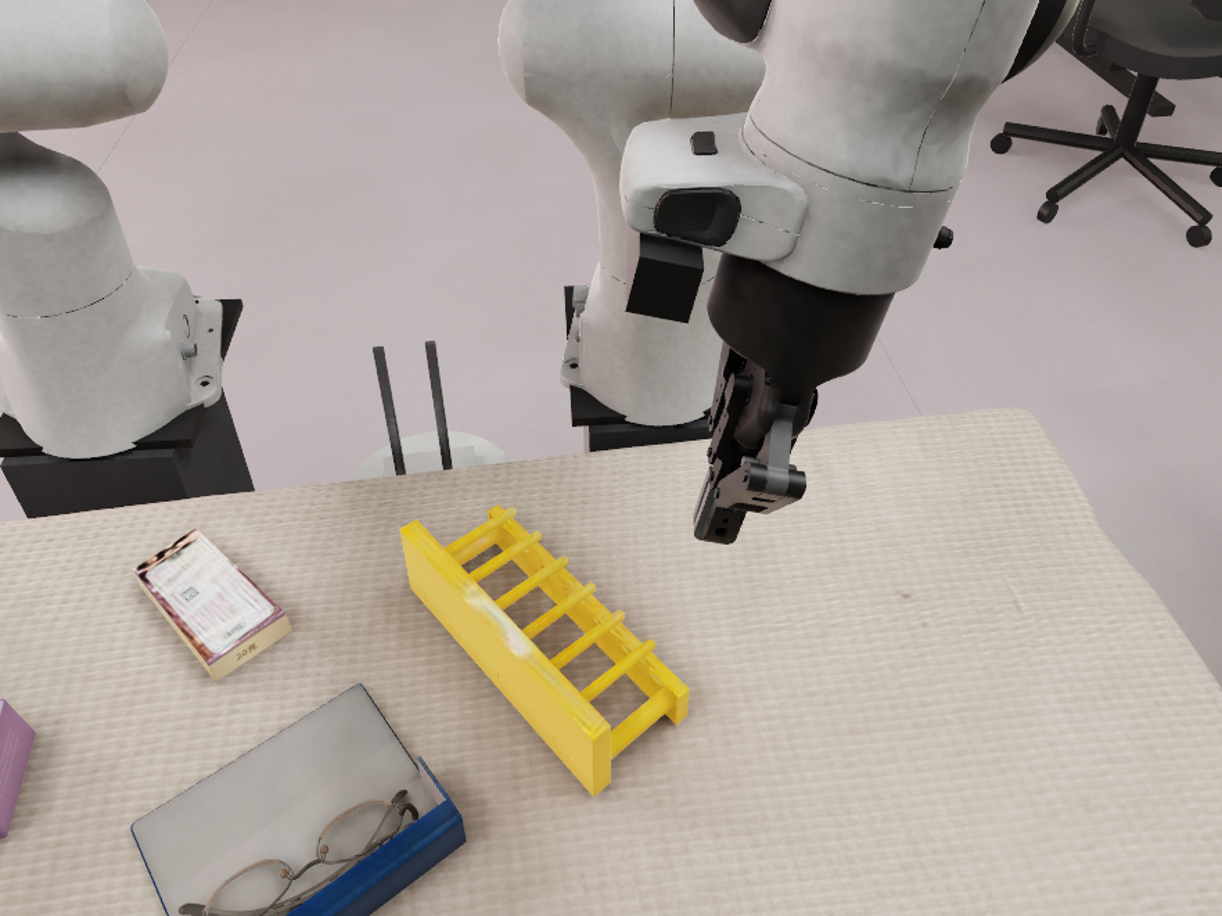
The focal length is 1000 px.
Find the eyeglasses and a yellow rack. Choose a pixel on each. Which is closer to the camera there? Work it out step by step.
Eyeglasses: pixel (255, 884), depth ≈ 57.7 cm
Yellow rack: pixel (460, 591), depth ≈ 67.9 cm
Compare the depths: 57.7 < 67.9
Closer: eyeglasses
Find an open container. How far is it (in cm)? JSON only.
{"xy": [298, 771], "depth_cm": 64.5}
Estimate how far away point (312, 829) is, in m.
0.617
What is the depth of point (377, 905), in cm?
58.1
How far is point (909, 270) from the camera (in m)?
0.391
